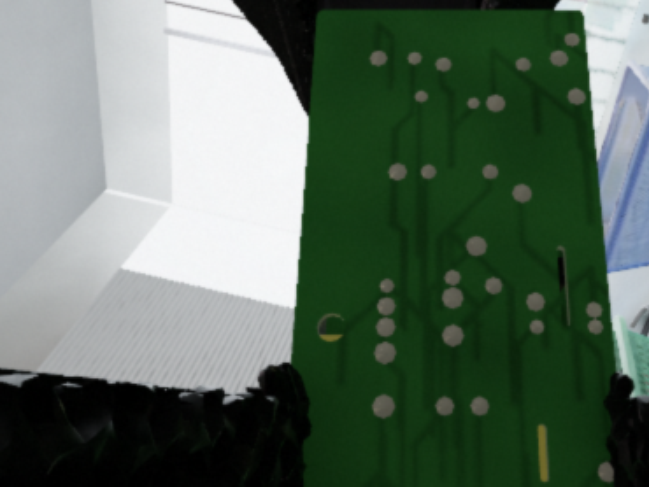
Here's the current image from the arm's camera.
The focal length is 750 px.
What distance separates point (255,21) from the camera in mm?

About 162 mm

How far is point (7,389) from where the picture was taken in mm?

About 32 mm

is point (623,121) closer than 2200 mm to the camera

Yes

Point (328,160) to point (51,377), how far in mm?

About 60 mm

Along the viewing direction, how far away is point (486,335) in mm?

About 84 mm

Nearer to camera: point (51,377), or point (328,160)?

Point (51,377)

Is point (383,155) less than 70 mm from the camera?

No

Point (383,155) from point (7,389), distance in mm?

About 65 mm

